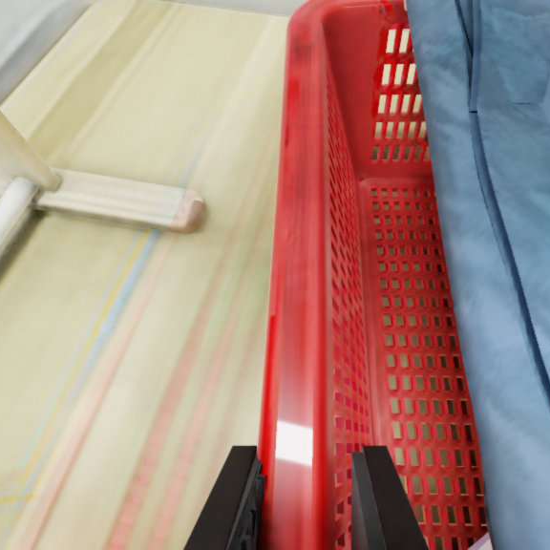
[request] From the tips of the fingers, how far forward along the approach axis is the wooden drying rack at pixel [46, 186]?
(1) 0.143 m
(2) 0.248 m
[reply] (1)
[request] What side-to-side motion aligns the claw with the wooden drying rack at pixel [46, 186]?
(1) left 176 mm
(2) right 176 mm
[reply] (1)
